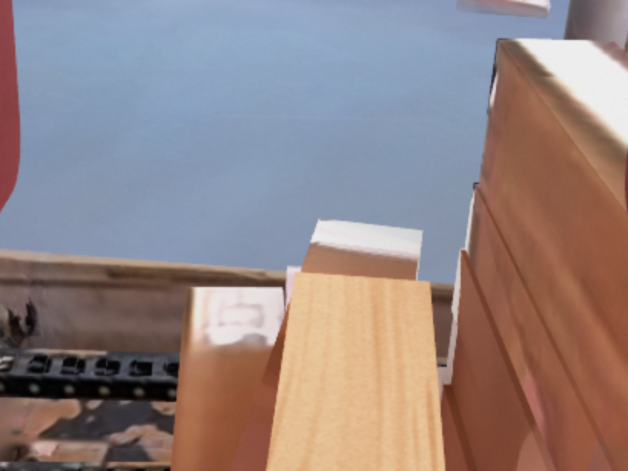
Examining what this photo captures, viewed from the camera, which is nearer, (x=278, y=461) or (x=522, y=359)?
(x=278, y=461)

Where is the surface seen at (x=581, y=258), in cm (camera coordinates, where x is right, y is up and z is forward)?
(7.1, -0.6, 28.3)

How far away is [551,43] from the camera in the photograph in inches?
14.60

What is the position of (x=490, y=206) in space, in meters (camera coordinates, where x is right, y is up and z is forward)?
(0.063, 0.010, 0.380)

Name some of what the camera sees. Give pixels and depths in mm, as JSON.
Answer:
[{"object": "light wooden plank", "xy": [380, 468], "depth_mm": 251}]

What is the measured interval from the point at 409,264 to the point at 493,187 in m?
0.05

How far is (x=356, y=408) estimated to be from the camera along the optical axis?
10.67 inches

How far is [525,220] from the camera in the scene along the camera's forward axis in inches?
13.22

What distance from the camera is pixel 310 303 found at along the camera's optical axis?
317 mm

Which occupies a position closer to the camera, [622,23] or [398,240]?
[398,240]

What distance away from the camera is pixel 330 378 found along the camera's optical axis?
11.12 inches

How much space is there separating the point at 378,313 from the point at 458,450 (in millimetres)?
108

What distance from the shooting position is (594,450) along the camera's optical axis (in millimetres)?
266

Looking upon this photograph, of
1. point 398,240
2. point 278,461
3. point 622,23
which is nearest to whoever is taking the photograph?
point 278,461

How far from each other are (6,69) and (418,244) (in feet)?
0.91

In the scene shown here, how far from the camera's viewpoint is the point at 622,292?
25.4cm

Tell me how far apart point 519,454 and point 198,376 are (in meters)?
0.13

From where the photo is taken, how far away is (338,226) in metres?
0.42
